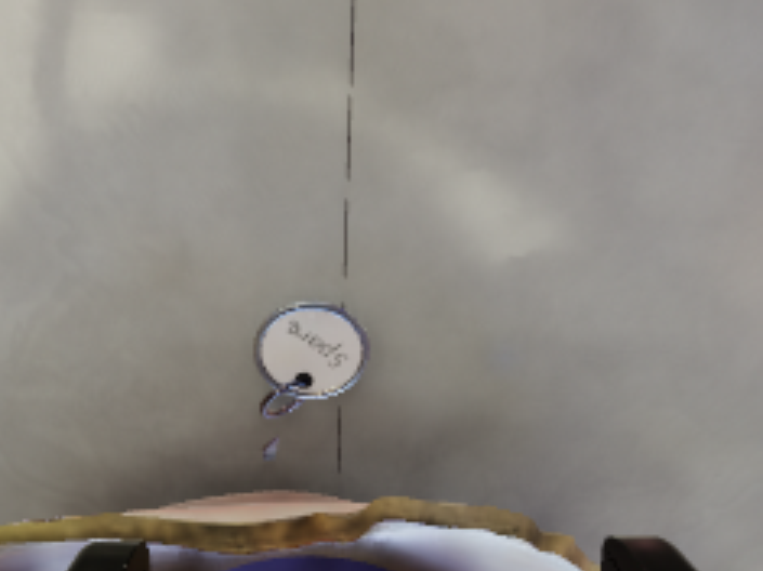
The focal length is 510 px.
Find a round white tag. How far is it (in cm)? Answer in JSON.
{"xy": [293, 342], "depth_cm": 13.5}
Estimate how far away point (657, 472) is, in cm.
16.0
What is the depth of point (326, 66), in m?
0.108
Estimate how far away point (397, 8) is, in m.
0.104
